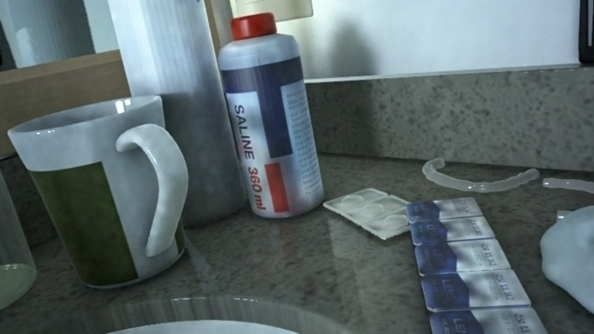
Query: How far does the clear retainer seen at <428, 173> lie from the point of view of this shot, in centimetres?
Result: ~38.9 cm
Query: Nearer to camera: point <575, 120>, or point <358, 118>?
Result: point <575, 120>
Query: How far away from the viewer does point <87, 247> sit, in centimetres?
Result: ~30.0 cm
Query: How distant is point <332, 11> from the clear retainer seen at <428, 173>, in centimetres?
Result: ~19.3 cm
